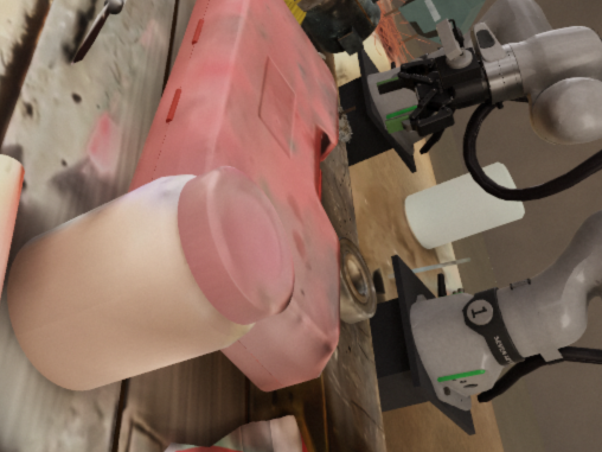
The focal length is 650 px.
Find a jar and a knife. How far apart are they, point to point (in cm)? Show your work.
Jar: pixel (102, 317), depth ≈ 38.2 cm
Knife: pixel (113, 4), depth ≈ 62.6 cm
Gap across the image ≈ 24.0 cm
Depth gap = 62.6 − 38.2 = 24.4 cm
Straight-line distance = √(gap across the image² + depth gap²) = √(24.0² + 24.4²) = 34.2 cm
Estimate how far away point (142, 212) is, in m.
0.380
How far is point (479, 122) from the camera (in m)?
1.068
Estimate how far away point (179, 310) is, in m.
0.365
